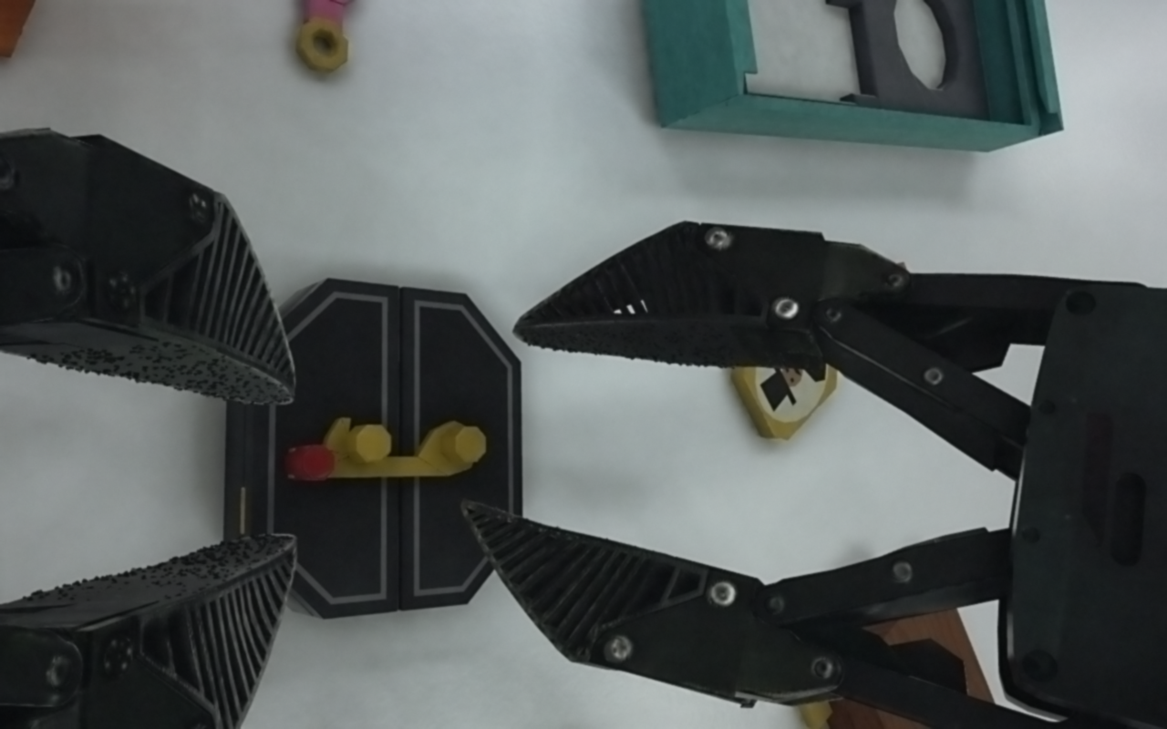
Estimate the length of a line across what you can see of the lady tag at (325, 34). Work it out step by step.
Real size ≈ 1.3 cm
Opposite edges: (296, 31), (345, 37)
Size in pixels = √((345 - 296)² + (37 - 31)²) = 49 px
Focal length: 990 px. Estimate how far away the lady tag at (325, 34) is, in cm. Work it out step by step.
Depth = focal length · real size / size in pixels = 990 · 1.3 / 49 = 26.3 cm
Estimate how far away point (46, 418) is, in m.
0.23
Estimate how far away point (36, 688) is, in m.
0.11
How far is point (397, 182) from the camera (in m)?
0.29
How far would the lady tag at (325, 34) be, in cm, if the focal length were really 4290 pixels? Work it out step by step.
Depth = focal length · real size / size in pixels = 4290 · 1.3 / 49 = 113.8 cm
